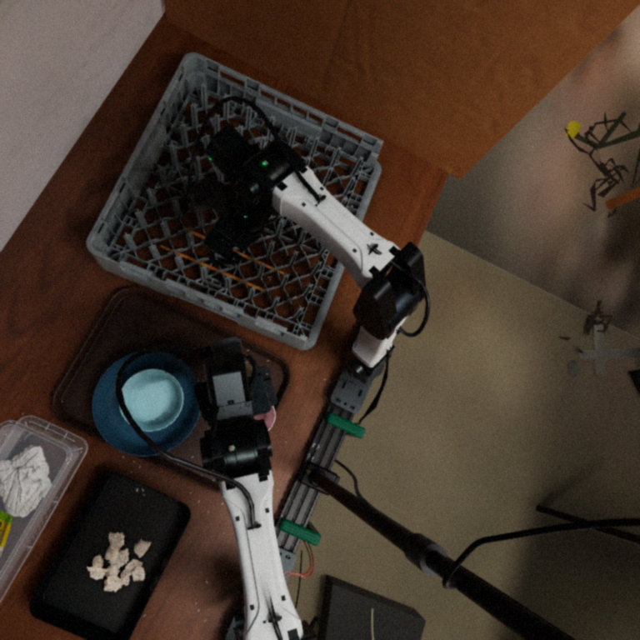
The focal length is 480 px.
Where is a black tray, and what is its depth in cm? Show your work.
Location: (128, 513)
Opposite edges: (65, 538), (157, 584)
Apparent size = √((157 - 65)² + (584 - 538)²) = 103 px
True size ≈ 18.7 cm
Distance = focal length × true size / apparent size = 480 × 18.7 / 103 = 87.1 cm
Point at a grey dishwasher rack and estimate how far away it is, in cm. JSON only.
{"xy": [202, 69], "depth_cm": 105.2}
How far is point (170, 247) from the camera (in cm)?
103.8
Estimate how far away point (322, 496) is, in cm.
174.1
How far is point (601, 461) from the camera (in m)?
1.986
